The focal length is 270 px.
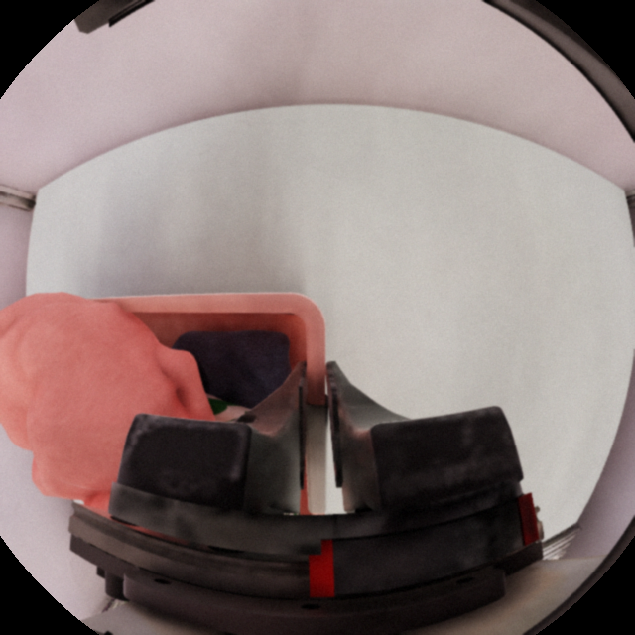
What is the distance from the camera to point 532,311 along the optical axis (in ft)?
0.774

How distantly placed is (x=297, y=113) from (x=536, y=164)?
310mm

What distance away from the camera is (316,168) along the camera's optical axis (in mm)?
237

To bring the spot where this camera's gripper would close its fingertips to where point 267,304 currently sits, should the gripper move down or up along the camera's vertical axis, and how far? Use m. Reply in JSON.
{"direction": "up", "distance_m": 0.028}

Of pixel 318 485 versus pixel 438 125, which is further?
pixel 438 125

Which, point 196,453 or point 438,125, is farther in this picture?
point 438,125

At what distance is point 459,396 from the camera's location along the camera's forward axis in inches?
9.68

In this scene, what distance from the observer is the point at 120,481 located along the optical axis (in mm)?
25

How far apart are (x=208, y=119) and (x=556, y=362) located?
0.524 m

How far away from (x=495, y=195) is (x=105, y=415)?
14.45 inches

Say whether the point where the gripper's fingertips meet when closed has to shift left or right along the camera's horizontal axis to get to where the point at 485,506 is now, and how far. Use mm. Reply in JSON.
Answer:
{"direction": "right", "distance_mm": 22}

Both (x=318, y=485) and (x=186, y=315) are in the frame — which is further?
(x=186, y=315)

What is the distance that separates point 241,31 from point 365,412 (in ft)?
0.928

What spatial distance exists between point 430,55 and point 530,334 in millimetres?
313

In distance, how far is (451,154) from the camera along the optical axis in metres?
0.229

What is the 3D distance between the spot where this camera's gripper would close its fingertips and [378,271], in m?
0.134

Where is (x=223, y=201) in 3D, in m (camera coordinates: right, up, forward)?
(-0.096, 0.119, 0.243)

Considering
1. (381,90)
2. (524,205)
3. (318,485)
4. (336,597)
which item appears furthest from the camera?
(524,205)

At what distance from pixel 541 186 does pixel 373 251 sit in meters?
0.257

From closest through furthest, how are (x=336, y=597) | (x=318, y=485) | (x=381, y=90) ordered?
(x=336, y=597)
(x=318, y=485)
(x=381, y=90)

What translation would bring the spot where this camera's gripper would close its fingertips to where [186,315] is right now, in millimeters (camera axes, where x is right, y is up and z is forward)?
(-117, 25, 77)

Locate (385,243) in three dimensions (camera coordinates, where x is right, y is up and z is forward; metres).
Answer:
(0.064, 0.070, 0.240)

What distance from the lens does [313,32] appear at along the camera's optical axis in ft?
0.427

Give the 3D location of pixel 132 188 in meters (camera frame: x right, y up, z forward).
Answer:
(-0.230, 0.161, 0.246)

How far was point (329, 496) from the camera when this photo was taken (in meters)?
0.260

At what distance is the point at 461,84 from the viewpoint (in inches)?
6.74

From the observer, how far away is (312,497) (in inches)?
5.49
